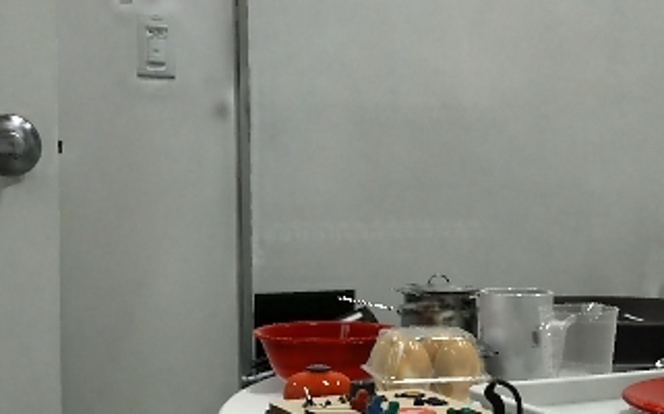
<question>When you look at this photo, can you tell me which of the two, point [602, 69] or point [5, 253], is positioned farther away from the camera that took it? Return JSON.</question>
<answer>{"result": "point [602, 69]"}</answer>
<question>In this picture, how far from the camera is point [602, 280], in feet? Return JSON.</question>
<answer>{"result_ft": 8.3}</answer>
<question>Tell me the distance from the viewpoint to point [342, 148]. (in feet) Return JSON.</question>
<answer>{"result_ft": 7.4}</answer>
